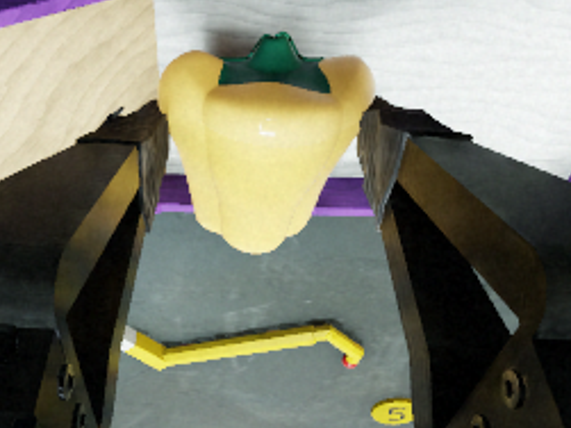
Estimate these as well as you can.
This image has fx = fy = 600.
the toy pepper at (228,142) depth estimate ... 5.0 in
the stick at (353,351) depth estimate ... 10.6 in
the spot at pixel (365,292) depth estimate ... 9.9 in
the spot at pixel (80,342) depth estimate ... 4.1 in
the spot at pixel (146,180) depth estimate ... 4.8 in
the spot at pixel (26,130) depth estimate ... 6.0 in
